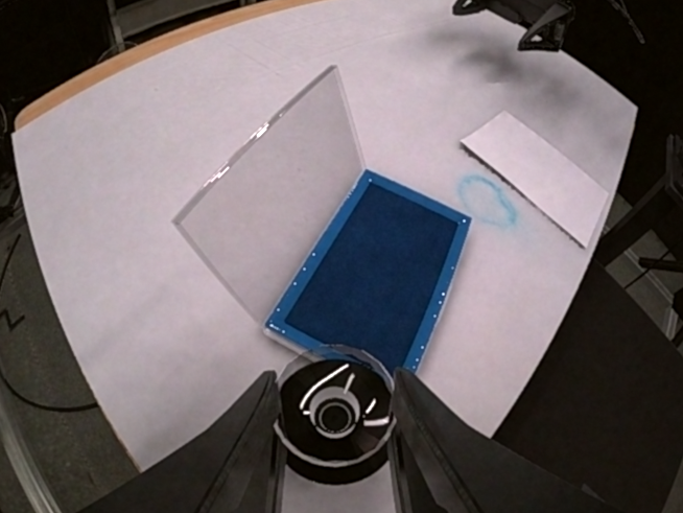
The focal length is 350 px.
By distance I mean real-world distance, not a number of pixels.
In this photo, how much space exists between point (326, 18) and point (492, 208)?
35.9 cm

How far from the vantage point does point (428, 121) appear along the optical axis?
12.15 inches

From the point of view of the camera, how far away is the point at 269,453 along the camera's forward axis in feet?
0.260

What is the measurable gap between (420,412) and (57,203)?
29.6cm

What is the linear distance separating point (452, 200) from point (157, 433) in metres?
0.255

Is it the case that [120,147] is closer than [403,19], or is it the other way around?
[120,147]

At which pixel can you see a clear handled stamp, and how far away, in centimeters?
(329, 418), 7.7 centimeters

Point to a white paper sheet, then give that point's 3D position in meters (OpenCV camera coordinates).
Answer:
(530, 162), at (0.183, -0.089, 0.297)

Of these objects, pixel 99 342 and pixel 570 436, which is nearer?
pixel 99 342

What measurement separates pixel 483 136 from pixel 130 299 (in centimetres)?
32.4

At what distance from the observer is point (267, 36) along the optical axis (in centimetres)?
36.9

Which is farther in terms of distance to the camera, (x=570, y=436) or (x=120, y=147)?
(x=570, y=436)

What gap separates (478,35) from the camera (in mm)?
449

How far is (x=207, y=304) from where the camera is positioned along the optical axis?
19.7cm

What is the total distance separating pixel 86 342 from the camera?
6.65 inches

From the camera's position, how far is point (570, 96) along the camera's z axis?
1.287 ft

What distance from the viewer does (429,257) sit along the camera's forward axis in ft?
0.711

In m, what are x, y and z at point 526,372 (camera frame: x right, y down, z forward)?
(0.119, 0.076, 0.197)

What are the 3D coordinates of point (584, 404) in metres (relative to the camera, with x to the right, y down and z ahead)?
(0.321, 0.201, 0.360)
